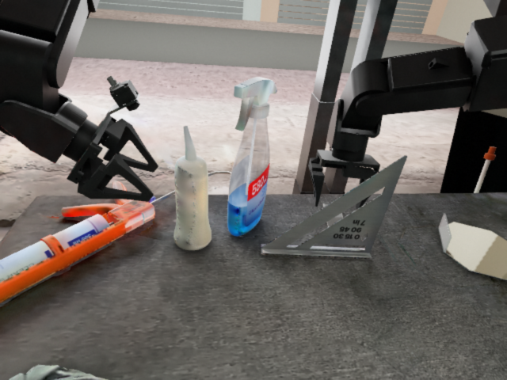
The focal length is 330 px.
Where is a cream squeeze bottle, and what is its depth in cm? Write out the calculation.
Position in the image: (194, 182)
Edge pixels: (175, 202), (208, 202)
Apparent span = 208 − 175 = 33 px
True span ≈ 4.9 cm
Depth = focal length × true span / apparent span = 330 × 4.9 / 33 = 49.0 cm
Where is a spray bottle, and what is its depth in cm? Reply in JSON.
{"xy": [257, 150], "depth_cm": 50.1}
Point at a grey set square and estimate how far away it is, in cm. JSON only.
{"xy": [364, 222], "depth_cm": 52.4}
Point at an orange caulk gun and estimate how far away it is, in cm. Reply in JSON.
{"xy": [82, 242], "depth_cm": 47.6}
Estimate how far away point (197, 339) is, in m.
0.412
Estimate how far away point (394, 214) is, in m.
0.673
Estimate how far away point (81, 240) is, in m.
0.478
